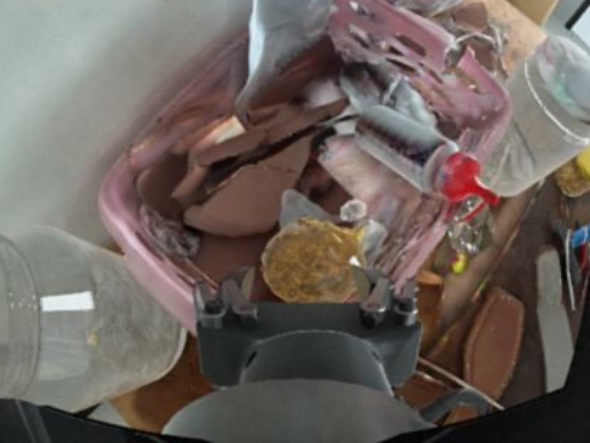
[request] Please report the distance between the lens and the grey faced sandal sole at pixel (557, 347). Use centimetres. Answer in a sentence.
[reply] The camera's distance to the grey faced sandal sole at pixel (557, 347) comes out to 29.8 cm.
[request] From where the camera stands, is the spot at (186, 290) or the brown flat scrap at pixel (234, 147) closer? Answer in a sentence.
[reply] In this photo, of the spot at (186, 290) and the brown flat scrap at pixel (234, 147), the one closer to the camera is the spot at (186, 290).
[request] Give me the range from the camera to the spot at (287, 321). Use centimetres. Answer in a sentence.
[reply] The image puts the spot at (287, 321) at a depth of 12.8 cm.
